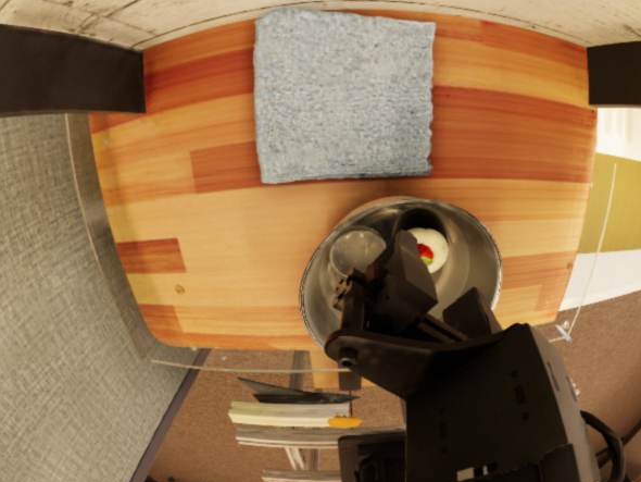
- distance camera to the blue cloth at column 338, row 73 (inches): 5
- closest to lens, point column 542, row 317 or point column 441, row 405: point column 441, row 405
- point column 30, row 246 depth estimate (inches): 5
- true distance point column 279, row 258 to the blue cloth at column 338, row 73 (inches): 5
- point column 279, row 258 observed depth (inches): 8
